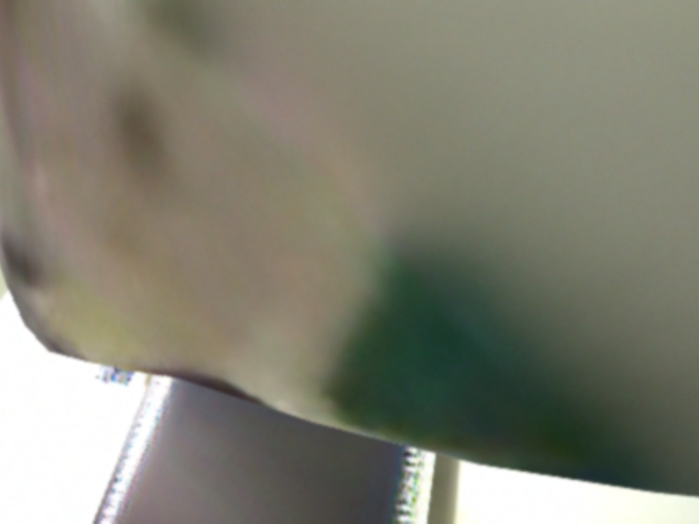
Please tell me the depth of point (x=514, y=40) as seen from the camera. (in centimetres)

7.9 cm

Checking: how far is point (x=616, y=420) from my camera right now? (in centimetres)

9.8 cm

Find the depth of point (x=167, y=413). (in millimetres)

250 mm

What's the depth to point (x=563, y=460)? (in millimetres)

106 mm

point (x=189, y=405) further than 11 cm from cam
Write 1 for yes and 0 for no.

1

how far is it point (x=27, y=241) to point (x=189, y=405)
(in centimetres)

13.6 cm

